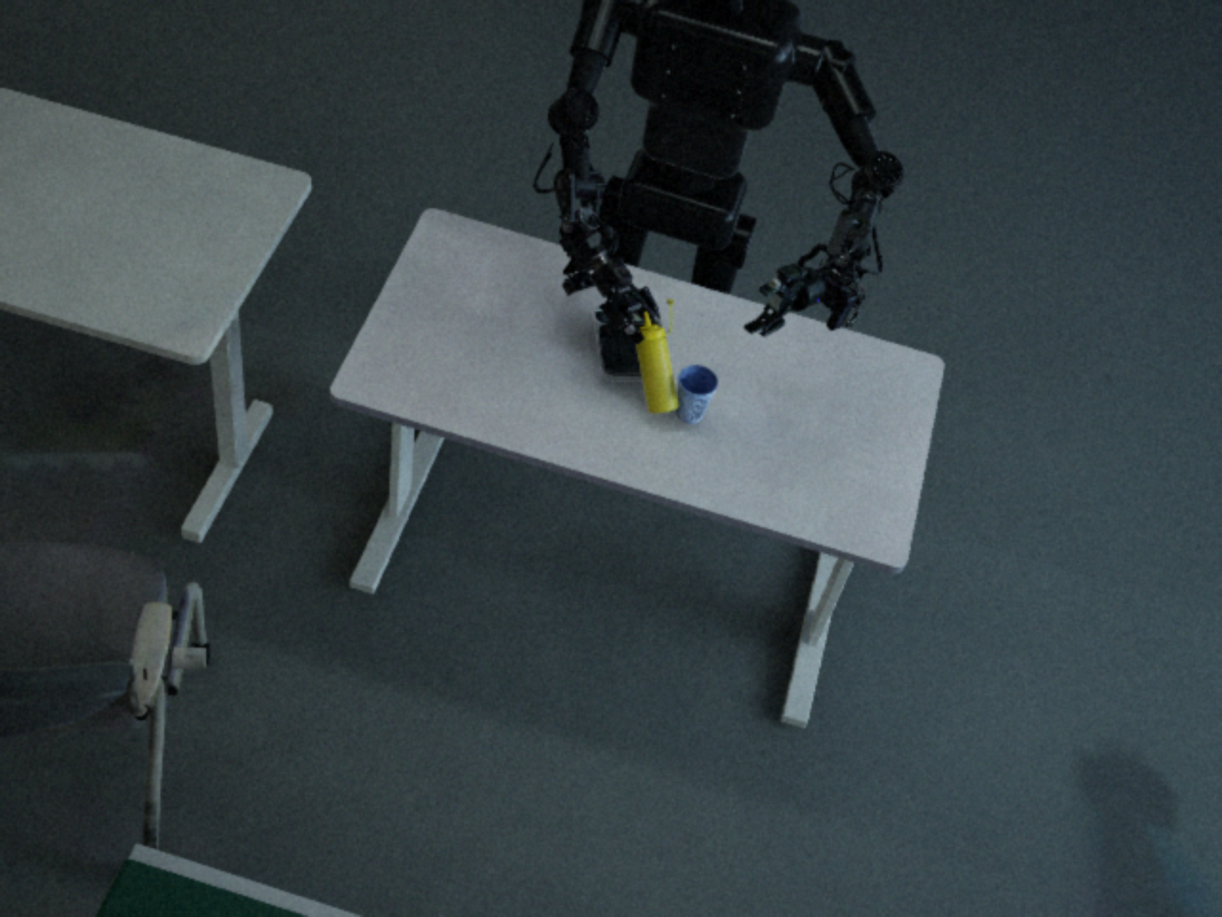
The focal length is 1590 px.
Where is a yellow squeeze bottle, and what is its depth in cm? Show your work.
Position in the image: (661, 383)
Endpoints: (651, 341), (664, 412)
Apparent span = sqrt((664 - 651)^2 + (412 - 341)^2) = 72 px
True span: about 14.6 cm
Distance from the camera = focal length * true span / apparent span = 1590 * 14.6 / 72 = 322.4 cm
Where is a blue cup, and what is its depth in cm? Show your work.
Position in the image: (690, 383)
Endpoints: (696, 365), (696, 422)
Apparent span = 422 - 365 = 57 px
True span: about 11.6 cm
Distance from the camera = focal length * true span / apparent span = 1590 * 11.6 / 57 = 323.6 cm
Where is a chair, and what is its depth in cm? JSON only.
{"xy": [73, 608], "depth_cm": 314.0}
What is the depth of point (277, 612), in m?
3.726
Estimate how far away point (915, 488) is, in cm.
324.7
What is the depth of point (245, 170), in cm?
355.8
